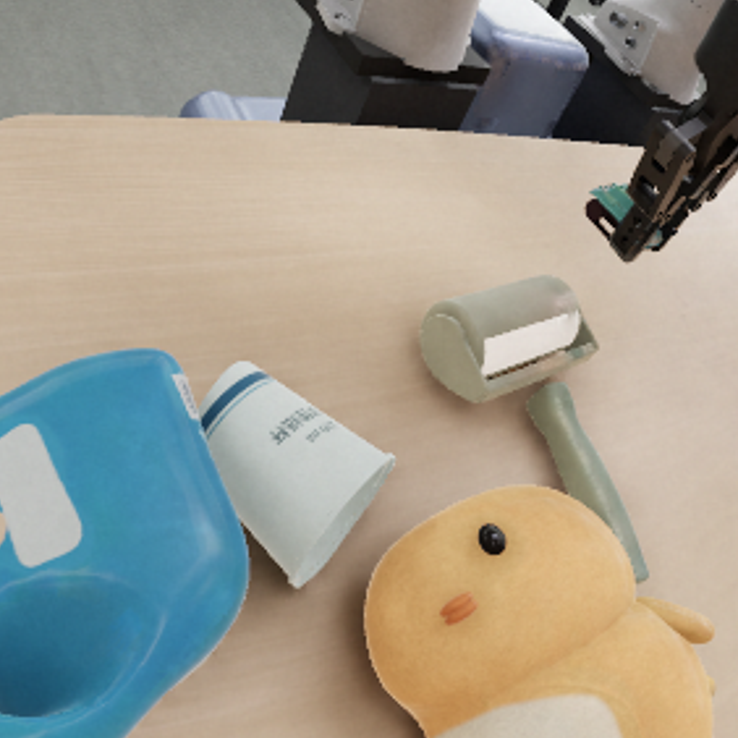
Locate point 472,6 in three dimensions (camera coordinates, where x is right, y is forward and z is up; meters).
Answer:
(0.119, 0.628, 0.352)

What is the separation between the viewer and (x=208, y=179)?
0.46 metres

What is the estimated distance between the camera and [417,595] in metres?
0.28

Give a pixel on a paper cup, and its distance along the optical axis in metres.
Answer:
[310,485], 0.279 metres

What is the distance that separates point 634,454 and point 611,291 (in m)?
0.16

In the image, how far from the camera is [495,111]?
0.86 metres

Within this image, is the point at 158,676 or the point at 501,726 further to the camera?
the point at 501,726

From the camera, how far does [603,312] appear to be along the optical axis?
0.54m

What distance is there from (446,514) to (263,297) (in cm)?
18.0

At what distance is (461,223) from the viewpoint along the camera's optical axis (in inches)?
21.10

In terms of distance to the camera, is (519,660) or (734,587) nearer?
(519,660)

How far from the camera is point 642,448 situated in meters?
0.47

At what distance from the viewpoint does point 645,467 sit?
0.46 metres

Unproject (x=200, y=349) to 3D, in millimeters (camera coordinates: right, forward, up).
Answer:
(-92, 372, 10)

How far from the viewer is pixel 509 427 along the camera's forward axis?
1.407 feet

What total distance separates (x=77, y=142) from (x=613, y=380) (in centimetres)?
42.1

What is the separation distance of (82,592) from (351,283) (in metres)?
0.28

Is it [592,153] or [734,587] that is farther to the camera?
[592,153]
